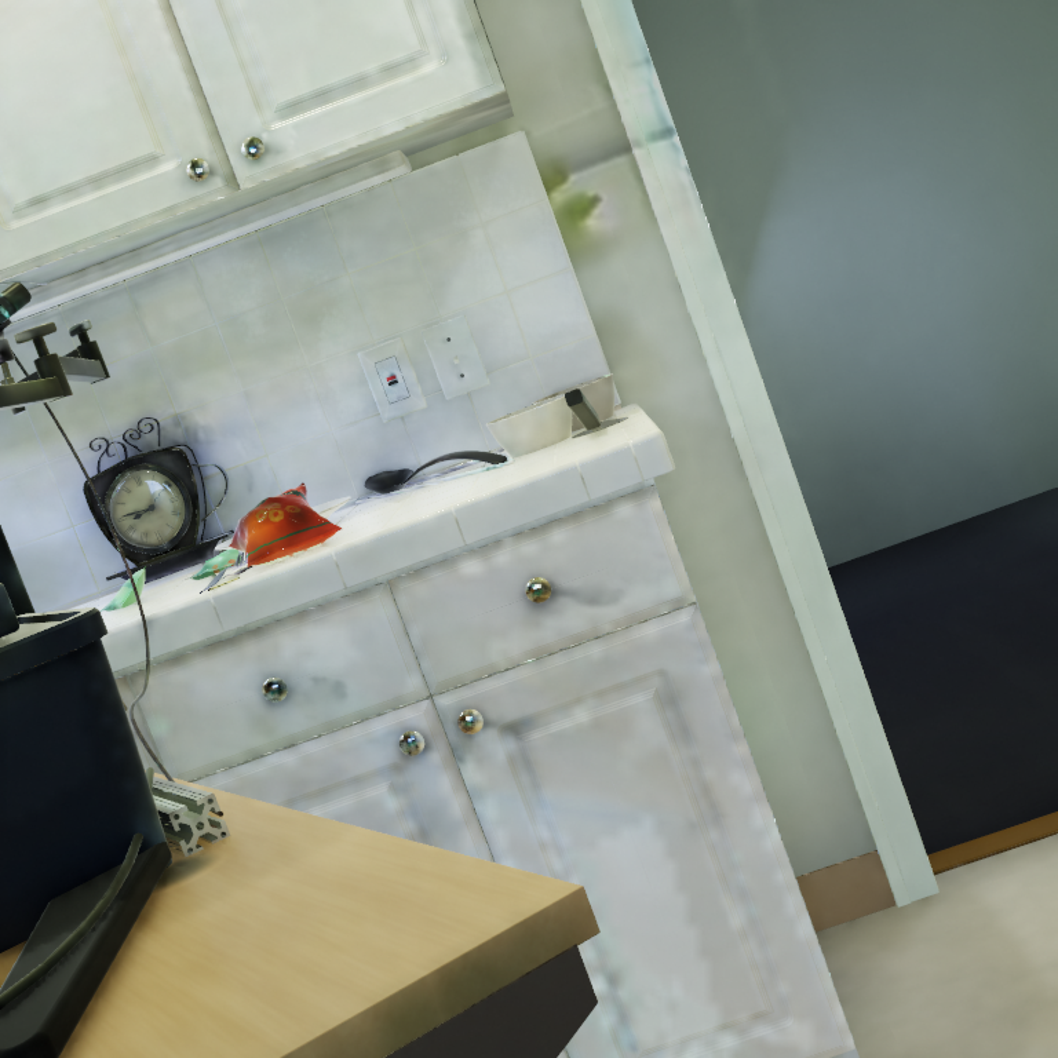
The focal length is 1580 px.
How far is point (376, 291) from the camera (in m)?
2.469
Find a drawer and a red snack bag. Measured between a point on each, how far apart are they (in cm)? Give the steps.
Drawer: pixel (299, 667), depth ≈ 191.9 cm
Red snack bag: pixel (291, 518), depth ≈ 198.3 cm
Difference across the image ≈ 18.2 cm
Depth difference = 198.3 − 191.9 = 6.4 cm
Distance = √(difference across the image² + depth difference²) = √(18.2² + 6.4²) = 19.3 cm
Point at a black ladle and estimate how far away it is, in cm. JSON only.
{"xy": [387, 485], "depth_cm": 247.5}
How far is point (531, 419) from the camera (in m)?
2.216
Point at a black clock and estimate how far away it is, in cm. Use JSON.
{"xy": [168, 496], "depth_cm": 245.0}
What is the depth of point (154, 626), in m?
1.904
